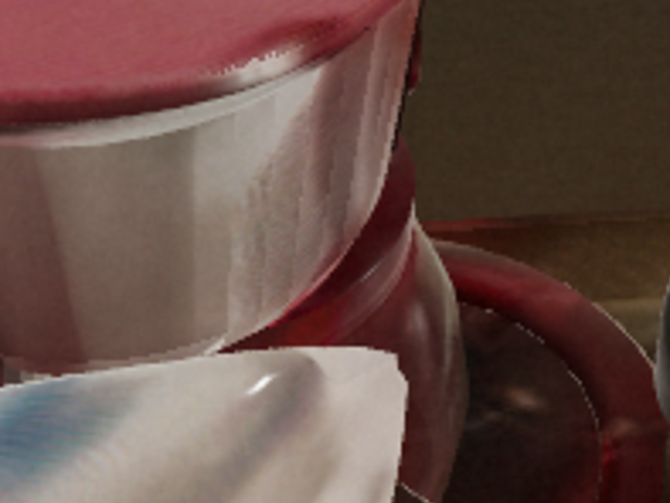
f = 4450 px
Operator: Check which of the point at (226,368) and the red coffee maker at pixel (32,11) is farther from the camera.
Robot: the red coffee maker at pixel (32,11)
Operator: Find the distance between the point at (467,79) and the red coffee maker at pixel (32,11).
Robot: 14.0 inches
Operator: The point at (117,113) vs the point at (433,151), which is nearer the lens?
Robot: the point at (117,113)
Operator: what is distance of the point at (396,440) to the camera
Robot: 36.1 inches
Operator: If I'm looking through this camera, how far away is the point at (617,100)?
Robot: 53.7 inches
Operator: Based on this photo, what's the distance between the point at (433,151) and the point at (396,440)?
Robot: 17.4 inches
